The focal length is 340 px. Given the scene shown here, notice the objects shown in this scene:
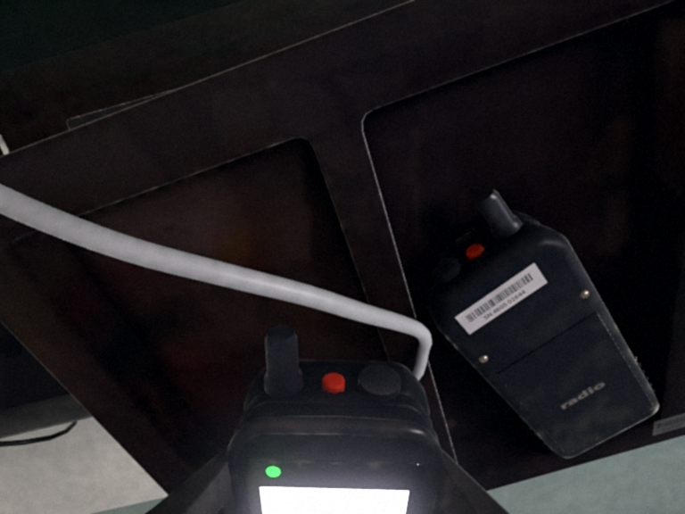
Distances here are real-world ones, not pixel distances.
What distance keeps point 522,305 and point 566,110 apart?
72 millimetres

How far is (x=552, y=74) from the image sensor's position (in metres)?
0.118

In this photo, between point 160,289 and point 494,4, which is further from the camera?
point 160,289

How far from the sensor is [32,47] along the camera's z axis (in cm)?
34.8

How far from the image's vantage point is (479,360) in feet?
0.437

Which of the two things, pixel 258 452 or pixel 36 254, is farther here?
pixel 36 254

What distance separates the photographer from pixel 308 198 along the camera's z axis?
0.129m

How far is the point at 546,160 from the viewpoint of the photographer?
130mm

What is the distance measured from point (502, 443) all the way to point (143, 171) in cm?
20.9

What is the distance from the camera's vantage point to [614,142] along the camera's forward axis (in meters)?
0.130

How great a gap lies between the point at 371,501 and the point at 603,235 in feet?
0.457

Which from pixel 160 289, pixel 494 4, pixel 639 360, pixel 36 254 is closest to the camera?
pixel 494 4

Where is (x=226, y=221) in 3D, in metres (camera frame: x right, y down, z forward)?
(-0.044, -0.013, 0.130)

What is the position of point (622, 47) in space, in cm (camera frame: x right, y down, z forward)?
(9.5, -7.1, 11.6)

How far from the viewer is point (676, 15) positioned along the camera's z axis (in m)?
0.103

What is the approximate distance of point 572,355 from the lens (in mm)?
135

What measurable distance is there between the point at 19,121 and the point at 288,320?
1.364ft

